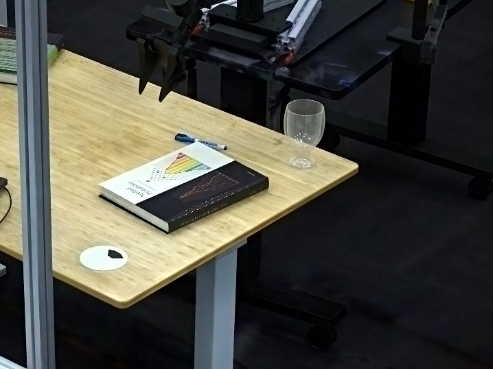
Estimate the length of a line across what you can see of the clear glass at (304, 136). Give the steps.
Real size ≈ 14.8 cm
Opposite edges: (304, 99), (304, 169)
Size in the image = 169 - 99 = 70 px
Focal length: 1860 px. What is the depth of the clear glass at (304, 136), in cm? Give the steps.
Depth = focal length * real size / size in the image = 1860 * 14.8 / 70 = 393.3 cm
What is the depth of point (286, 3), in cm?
454.8
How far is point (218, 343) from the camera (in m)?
3.887
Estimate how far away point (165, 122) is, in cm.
413.0
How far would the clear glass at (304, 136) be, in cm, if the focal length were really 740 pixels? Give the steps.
Depth = focal length * real size / size in the image = 740 * 14.8 / 70 = 156.5 cm
